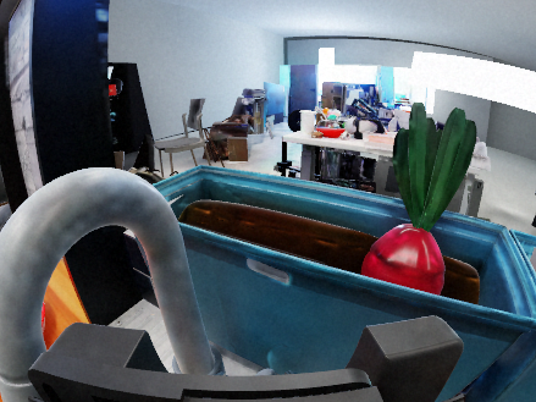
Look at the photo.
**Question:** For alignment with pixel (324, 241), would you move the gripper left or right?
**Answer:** My answer: right.

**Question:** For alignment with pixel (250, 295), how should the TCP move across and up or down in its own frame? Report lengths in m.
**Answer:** In the tool frame, pointing the fingers straight at pixel (250, 295) calls for a shift of 0.002 m to the left and 0.043 m up.

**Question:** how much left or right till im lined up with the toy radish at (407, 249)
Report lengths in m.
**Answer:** Roughly 0.081 m to the right for the toy radish at (407, 249).

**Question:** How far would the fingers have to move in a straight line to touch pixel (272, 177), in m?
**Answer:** That's about 0.147 m.

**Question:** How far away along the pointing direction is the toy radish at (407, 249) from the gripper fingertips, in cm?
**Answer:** About 1.0 cm, forward only.

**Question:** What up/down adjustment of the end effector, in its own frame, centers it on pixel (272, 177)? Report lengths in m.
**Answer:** The gripper's vertical error to pixel (272, 177), expressed in its own frame, is 0.096 m up.

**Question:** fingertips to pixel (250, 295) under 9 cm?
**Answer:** Yes.

